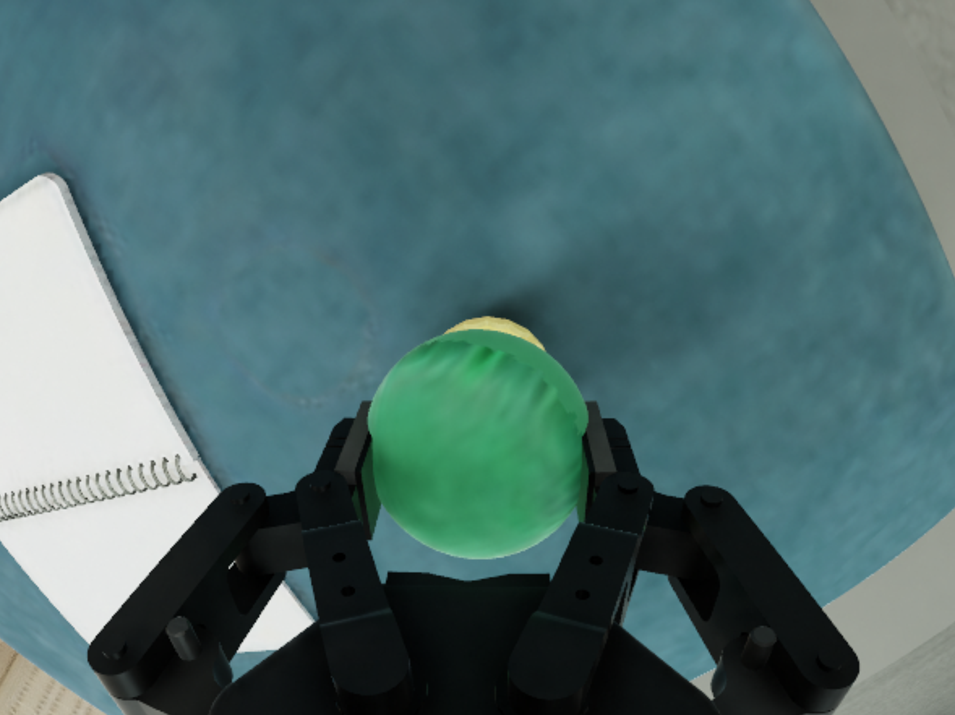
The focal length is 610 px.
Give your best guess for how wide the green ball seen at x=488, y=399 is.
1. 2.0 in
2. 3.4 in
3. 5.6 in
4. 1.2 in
1.

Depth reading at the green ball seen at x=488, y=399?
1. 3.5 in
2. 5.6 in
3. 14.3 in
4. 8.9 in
2.

